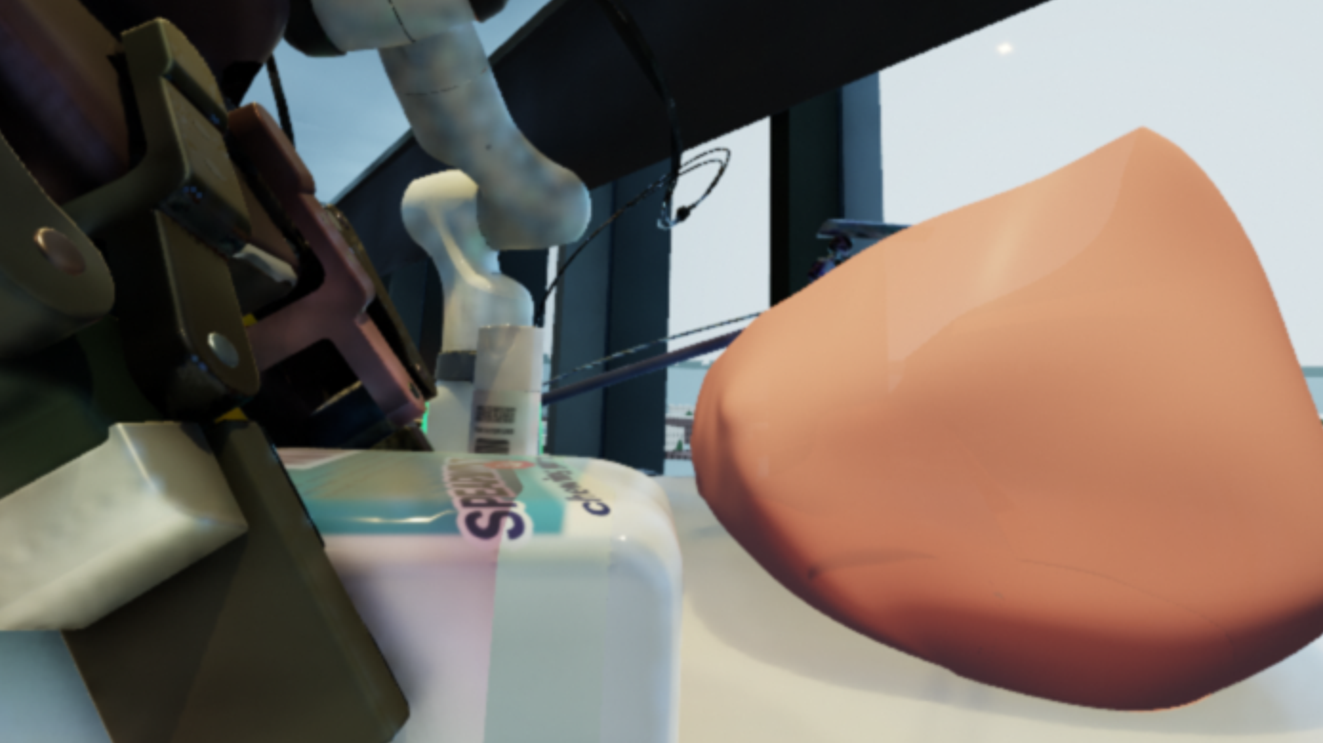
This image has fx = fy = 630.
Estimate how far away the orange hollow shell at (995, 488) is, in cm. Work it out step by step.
True size ≈ 16.1 cm
Edge pixels: (779, 583), (1298, 358)
Size in pixels = √((1298 - 779)² + (583 - 358)²) = 566 px
Distance from the camera = focal length · true size / size in pixels = 630 · 16.1 / 566 = 17.9 cm
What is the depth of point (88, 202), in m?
0.074
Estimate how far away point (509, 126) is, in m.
0.764
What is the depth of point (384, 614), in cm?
6.9
